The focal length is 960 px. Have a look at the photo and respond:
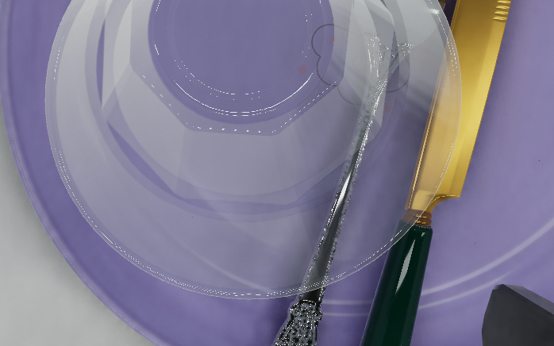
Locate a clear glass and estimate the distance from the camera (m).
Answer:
(207, 25), 0.267 m

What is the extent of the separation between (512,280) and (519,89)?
60 millimetres

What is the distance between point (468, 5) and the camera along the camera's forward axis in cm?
26.2

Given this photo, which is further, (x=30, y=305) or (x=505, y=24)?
(x=30, y=305)

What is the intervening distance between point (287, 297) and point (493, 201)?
0.229 ft

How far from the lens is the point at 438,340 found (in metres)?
0.299

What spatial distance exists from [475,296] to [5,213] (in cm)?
14.8

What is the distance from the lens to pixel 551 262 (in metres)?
0.297

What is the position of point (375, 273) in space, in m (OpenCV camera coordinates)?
(0.031, 0.031, 0.302)

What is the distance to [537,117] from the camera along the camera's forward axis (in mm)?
289

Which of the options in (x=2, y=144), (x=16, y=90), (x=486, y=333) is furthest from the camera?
(x=2, y=144)

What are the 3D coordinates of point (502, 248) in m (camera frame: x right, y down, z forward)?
(0.070, 0.023, 0.301)

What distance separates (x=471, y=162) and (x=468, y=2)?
0.053 meters

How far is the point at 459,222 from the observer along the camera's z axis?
298mm

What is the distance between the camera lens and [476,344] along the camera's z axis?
296mm

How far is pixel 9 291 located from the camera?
301 millimetres

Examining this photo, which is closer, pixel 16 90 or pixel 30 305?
pixel 16 90

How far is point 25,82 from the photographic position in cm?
25.9
